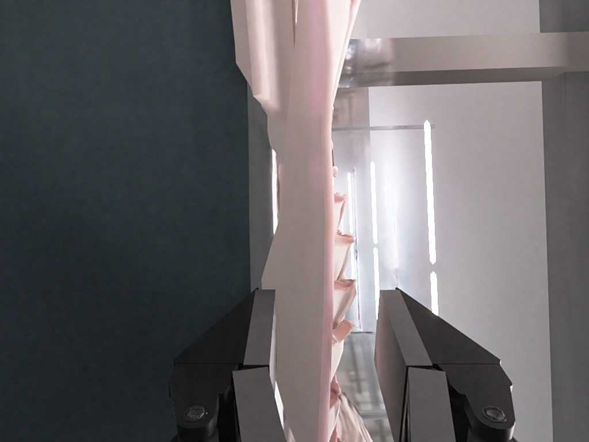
Operator: Which one is deeper in the image, pixel (345, 304) or pixel (286, 322)? Reply in plain English.
Robot: Checking pixel (286, 322) against pixel (345, 304), the farther from the camera turns out to be pixel (345, 304).
Operator: How far is pixel (287, 236) from the pale pink fabric @ (299, 363) (metres)? Reply in plain English.
Robot: The estimated distance from the pale pink fabric @ (299, 363) to pixel (287, 236) is 0.041 metres.
Operator: is the pale pink fabric @ (299, 363) closer than 0.09 metres to the camera
(yes/no)
Robot: no
Operator: Let me know how far beyond pixel (265, 75) pixel (287, 236) sits along the viewing direction. [metres] Reply in plain English.
Robot: From the viewpoint, pixel (287, 236) is farther than pixel (265, 75) by approximately 0.025 metres.
Operator: Pixel (297, 380) and pixel (247, 407): distance (metres)? Reply in plain English.
Robot: From pixel (297, 380) to pixel (247, 407) it is 0.055 metres.
